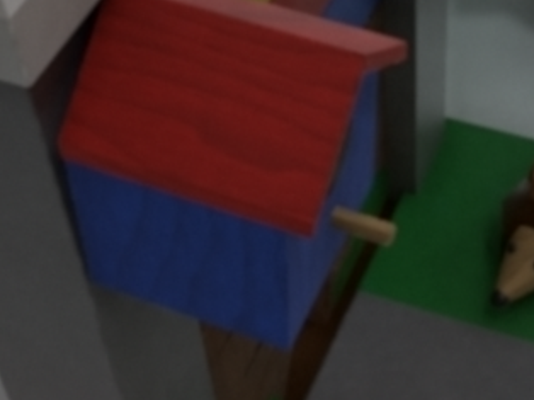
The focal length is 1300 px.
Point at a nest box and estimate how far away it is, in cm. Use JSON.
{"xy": [213, 162], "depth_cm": 16.4}
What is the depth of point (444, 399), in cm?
33.7
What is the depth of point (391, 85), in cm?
35.5
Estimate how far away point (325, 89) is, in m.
0.162
